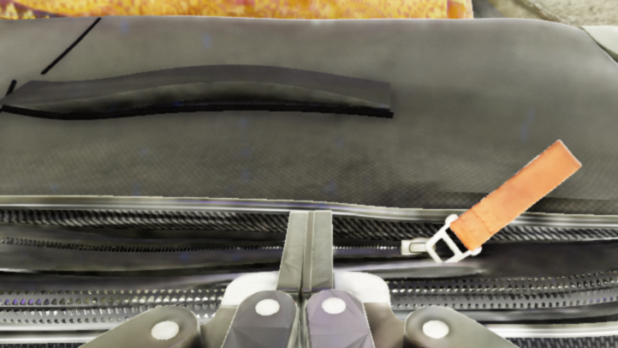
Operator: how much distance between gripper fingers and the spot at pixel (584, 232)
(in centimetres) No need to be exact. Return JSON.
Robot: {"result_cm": 9}
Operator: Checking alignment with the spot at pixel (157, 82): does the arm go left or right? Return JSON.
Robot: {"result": "left"}
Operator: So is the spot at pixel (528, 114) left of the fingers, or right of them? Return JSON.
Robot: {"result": "right"}
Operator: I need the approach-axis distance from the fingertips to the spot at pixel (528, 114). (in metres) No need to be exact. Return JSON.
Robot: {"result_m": 0.09}
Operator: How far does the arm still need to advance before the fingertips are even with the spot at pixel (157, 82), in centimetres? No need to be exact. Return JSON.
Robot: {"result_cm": 9}
